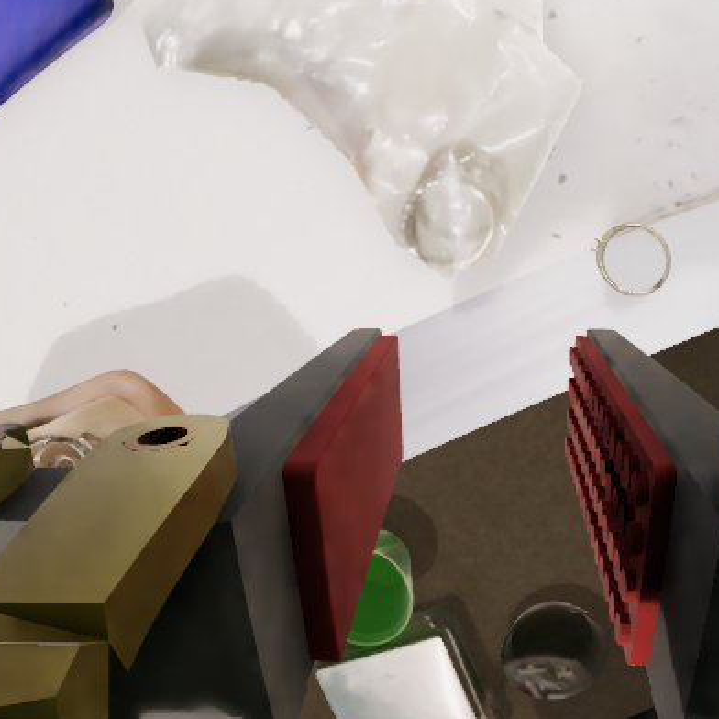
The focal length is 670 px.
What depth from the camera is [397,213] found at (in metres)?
0.16

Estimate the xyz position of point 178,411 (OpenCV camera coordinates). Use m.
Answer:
(-0.037, 0.010, 0.135)

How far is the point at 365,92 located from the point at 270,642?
139 mm

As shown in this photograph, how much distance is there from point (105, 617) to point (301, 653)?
3.6 cm

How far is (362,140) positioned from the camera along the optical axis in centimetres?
16.0

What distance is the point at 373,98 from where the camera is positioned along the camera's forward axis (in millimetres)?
158

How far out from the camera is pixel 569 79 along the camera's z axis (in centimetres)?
15.1

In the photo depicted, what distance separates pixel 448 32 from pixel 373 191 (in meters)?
0.04

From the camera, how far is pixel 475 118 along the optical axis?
0.15m

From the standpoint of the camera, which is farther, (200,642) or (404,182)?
(404,182)

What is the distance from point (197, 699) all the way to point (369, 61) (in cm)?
14.8

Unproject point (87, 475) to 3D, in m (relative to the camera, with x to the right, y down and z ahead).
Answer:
(-0.019, 0.007, 0.043)

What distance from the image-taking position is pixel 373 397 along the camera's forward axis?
0.09m

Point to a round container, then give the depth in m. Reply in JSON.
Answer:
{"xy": [569, 659], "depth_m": 0.549}

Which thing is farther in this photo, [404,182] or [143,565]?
[404,182]

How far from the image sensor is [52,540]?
0.111ft

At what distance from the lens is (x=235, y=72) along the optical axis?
0.545ft

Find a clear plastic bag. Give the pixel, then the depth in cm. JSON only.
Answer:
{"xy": [345, 6], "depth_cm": 15.6}
